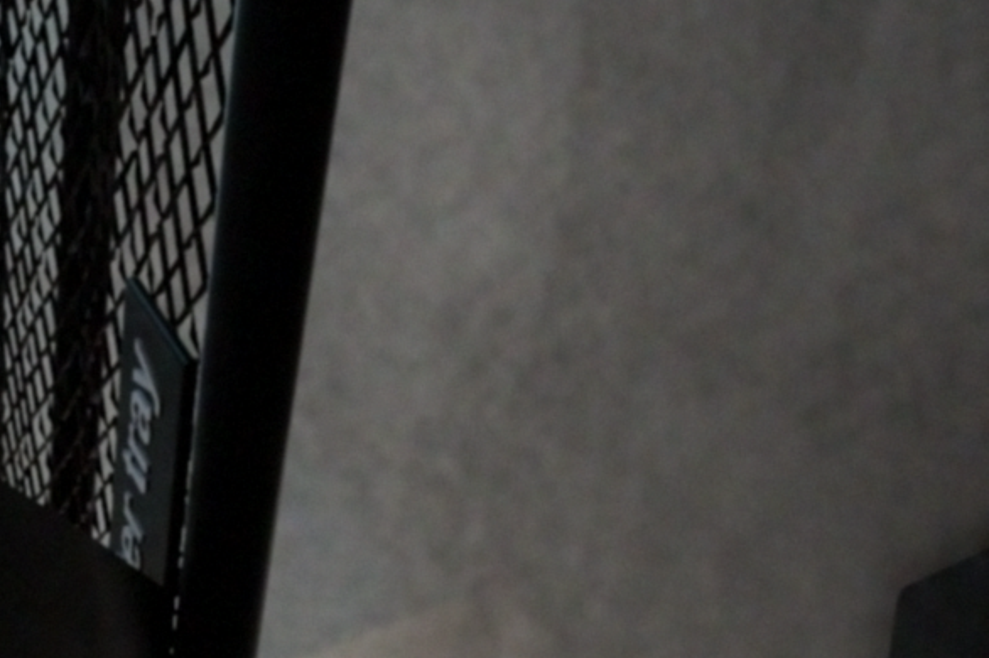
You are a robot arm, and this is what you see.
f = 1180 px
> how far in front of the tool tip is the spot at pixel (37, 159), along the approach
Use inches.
1.3 in along the approach axis.
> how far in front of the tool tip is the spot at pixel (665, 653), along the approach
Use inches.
1.0 in along the approach axis.
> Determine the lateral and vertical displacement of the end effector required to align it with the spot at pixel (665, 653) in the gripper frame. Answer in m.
The gripper should go 0.015 m right and 0.019 m down.
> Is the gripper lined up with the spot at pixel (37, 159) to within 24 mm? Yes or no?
No.
